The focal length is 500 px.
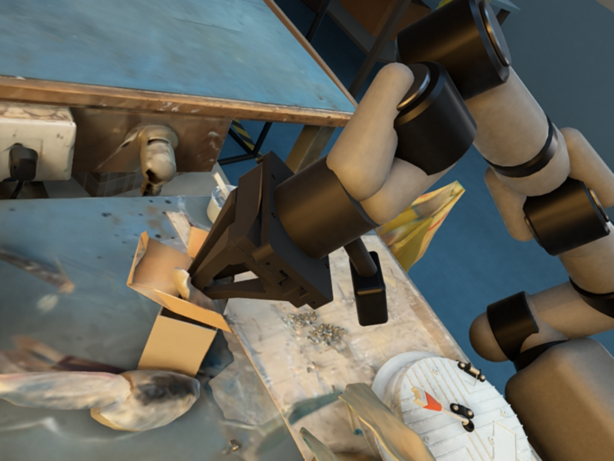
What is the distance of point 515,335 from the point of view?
73.2cm

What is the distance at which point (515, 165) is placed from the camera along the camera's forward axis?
45.4 cm

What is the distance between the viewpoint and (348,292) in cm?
55.2

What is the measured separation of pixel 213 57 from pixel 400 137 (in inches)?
23.50

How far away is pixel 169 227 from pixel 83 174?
54.0 centimetres

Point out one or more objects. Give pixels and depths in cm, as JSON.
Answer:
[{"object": "beige crumpled sheet", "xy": [391, 434], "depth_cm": 37.5}, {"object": "small cardboard box", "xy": [201, 317], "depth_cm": 35.2}]

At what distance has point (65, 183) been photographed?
0.960 metres

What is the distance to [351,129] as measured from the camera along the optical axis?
0.981 ft

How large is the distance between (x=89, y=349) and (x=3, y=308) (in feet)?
0.224

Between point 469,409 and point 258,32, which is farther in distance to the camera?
point 258,32

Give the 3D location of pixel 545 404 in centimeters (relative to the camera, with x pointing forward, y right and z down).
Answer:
(66.7, 31.6, 23.0)

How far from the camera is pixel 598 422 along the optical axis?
61.7cm

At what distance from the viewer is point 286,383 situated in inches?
17.12

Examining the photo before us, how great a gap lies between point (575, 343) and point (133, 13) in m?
0.815

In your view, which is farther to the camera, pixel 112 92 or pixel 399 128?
pixel 112 92

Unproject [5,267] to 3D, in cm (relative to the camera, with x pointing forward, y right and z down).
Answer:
(39.7, -23.7, 2.9)

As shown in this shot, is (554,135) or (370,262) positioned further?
(554,135)

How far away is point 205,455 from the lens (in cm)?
36.3
